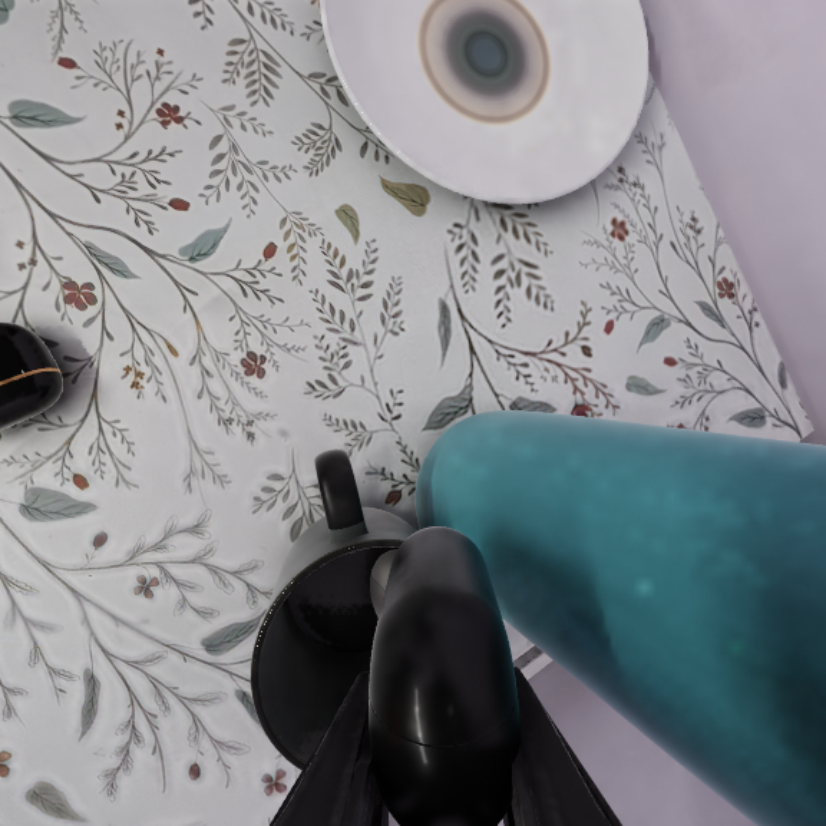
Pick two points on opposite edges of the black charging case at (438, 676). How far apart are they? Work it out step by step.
True size: about 2.2 cm
Edges: (369, 676), (514, 676)
Apparent size = 514 - 369 = 145 px
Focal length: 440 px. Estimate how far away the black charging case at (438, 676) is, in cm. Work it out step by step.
Depth = focal length * true size / apparent size = 440 * 2.2 / 145 = 6.7 cm
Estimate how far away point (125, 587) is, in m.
0.225
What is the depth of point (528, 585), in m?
0.129
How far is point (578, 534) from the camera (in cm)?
11.2
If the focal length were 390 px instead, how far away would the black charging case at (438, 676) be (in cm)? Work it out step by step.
Depth = focal length * true size / apparent size = 390 * 2.2 / 145 = 5.9 cm
